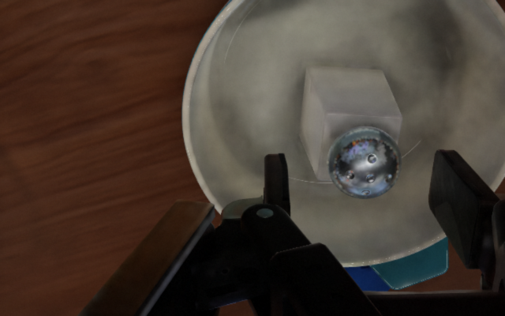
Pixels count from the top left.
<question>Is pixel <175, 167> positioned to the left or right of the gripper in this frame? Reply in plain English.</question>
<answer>That's left.</answer>
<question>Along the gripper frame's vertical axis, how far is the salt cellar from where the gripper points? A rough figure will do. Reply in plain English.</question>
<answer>Should be 2 cm up.</answer>
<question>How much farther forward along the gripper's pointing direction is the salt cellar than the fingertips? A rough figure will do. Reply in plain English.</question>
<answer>2 cm from the fingertips.</answer>
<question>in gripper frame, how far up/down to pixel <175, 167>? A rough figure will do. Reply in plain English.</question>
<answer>Go 3 cm down.</answer>
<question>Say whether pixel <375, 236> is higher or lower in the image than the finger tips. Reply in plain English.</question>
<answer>In the image, pixel <375, 236> appears lower than the finger tips.</answer>
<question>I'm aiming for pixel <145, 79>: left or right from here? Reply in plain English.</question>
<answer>Left, that's it.</answer>
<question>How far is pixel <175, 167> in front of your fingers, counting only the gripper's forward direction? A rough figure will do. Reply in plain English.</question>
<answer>8 cm forward.</answer>
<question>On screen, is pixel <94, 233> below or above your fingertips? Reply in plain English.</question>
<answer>Pixel <94, 233> appears below the fingertips in the photo.</answer>
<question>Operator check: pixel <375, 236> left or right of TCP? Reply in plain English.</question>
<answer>Right!</answer>
